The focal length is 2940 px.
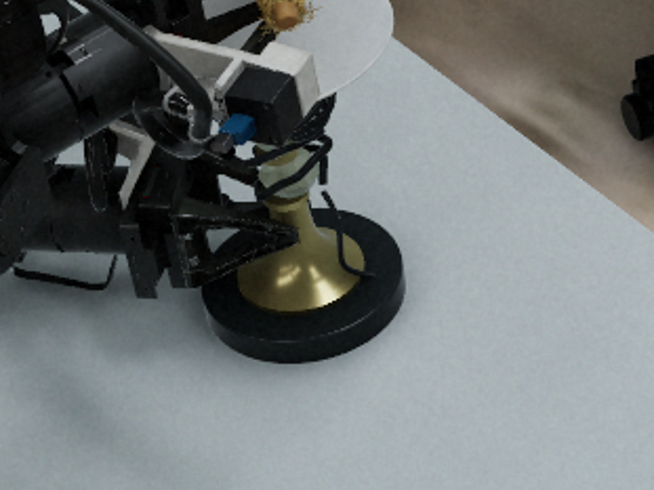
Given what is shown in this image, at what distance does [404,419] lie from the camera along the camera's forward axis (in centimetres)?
179.8

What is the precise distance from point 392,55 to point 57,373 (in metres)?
0.370

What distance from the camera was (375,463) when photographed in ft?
5.816

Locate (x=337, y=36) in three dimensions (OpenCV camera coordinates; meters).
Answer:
(0.006, -0.120, 1.695)

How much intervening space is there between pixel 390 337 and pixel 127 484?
0.642ft

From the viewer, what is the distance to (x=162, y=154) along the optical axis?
187.8 cm

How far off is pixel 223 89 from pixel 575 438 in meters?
0.386

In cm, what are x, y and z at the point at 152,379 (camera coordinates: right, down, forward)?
(-11.0, 8.5, 185.8)

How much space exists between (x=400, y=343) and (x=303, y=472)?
0.401 ft

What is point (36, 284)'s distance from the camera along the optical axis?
76.58 inches

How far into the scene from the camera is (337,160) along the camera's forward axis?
2001 millimetres

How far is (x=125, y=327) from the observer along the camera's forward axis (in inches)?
74.83

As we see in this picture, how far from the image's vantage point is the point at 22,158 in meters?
1.483

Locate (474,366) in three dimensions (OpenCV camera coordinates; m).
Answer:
(0.091, 0.076, 1.826)

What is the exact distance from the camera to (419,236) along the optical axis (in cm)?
192.8

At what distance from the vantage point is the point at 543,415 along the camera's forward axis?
5.853 ft
